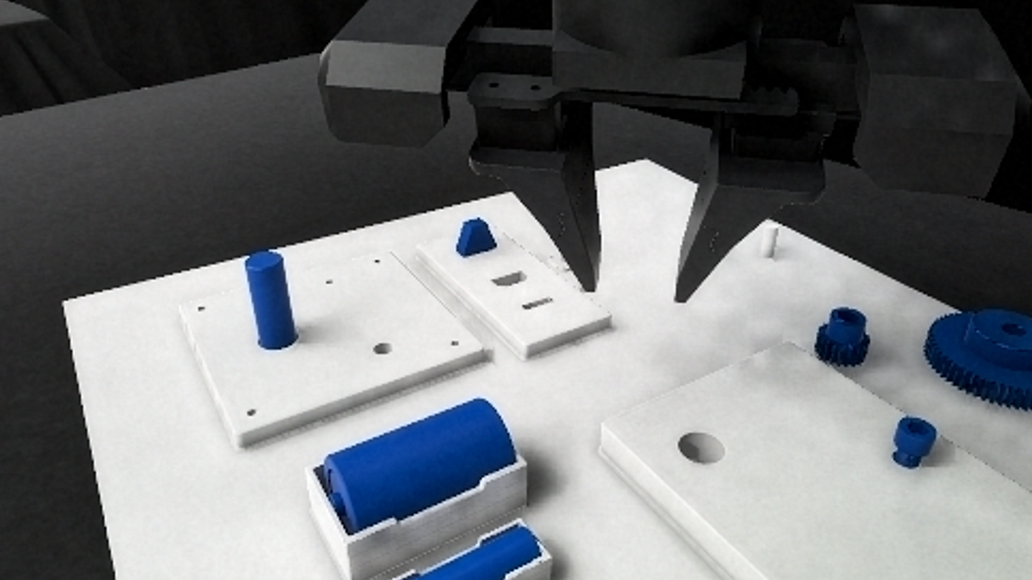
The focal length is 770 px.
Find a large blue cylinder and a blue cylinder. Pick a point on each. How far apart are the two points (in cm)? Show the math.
Large blue cylinder: pixel (433, 444), depth ≈ 25.5 cm
Blue cylinder: pixel (278, 329), depth ≈ 33.8 cm
Offset in the image plane ≈ 8.5 cm
Depth offset = 33.8 - 25.5 = 8.3 cm
Total distance = √(offset in the image plane² + depth offset²) = √(8.5² + 8.3²) = 11.9 cm
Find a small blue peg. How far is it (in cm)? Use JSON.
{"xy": [911, 448], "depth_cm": 26.7}
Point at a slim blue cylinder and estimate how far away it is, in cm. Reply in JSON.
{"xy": [465, 574], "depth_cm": 23.0}
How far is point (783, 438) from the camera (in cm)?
28.6
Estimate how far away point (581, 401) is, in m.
0.324
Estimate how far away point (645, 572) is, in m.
0.249
